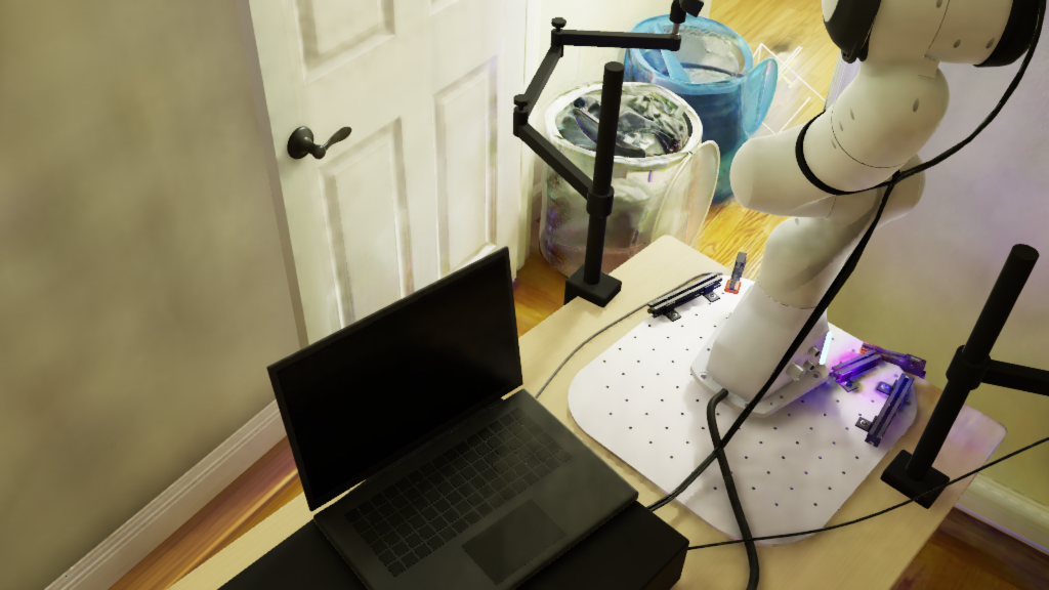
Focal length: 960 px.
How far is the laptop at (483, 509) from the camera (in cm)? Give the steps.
True size ~ 33.8 cm
Opposite edges: (362, 583), (588, 446)
Apparent size = sqrt((588 - 362)**2 + (583 - 446)**2) = 264 px
Distance = focal length * true size / apparent size = 960 * 33.8 / 264 = 122.9 cm
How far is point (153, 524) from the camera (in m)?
2.179
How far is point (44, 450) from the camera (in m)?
1.834
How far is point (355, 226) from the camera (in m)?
2.135
